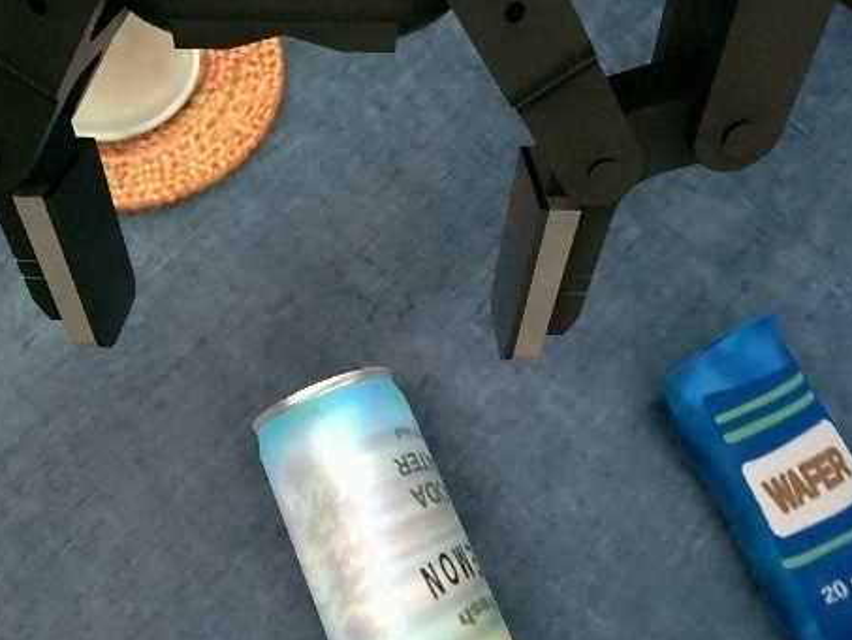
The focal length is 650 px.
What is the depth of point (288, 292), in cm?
28.0
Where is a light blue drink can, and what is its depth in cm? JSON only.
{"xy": [397, 548], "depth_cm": 19.8}
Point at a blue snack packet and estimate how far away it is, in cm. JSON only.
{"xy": [794, 458], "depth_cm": 25.0}
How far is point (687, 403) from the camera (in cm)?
26.0
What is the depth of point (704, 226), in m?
0.31
